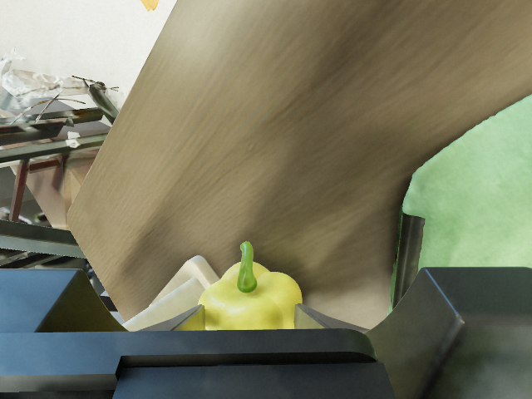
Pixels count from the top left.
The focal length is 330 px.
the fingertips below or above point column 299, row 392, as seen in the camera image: above
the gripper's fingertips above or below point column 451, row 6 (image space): below
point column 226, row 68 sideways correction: left: 0.3 in
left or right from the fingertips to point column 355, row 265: right
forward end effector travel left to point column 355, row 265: 0.2 in
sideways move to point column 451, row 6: right: 2.6 in
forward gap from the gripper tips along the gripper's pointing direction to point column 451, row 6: 0.5 in
